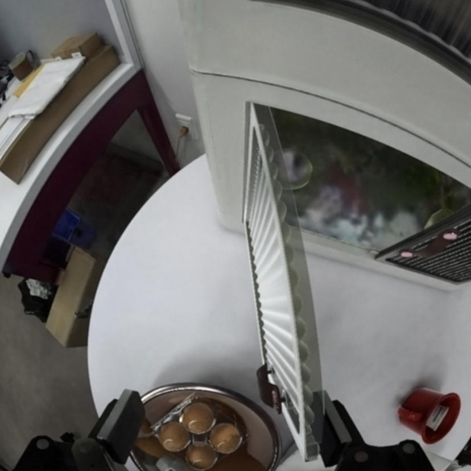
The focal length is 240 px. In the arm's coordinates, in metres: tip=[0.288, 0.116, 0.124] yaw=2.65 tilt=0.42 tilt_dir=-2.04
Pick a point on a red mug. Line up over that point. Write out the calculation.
Red mug: at (415, 417)
Where the gripper would land: (234, 338)
Offset right in the image ≈ 0.268 m
Offset up in the image ≈ -0.156 m
Image right, in the arm's axes = (cos(yaw), sin(yaw)) = (cos(2.65), sin(2.65)) = (-0.882, 0.472)
Image up, in the arm's axes = (-sin(yaw), cos(yaw)) = (-0.472, -0.882)
Move = offset right * image right + offset up * image up = 0.268 * (-0.882, 0.472) + (-0.156) * (-0.472, -0.882) = (-0.163, 0.264) m
New position = tip + move = (0.288, 0.116) + (-0.163, 0.264) = (0.125, 0.380) m
Distance to move = sqrt((-0.163)^2 + 0.264^2) = 0.310 m
Lined up already (within 0.02 m)? 0.310 >= 0.02, so no
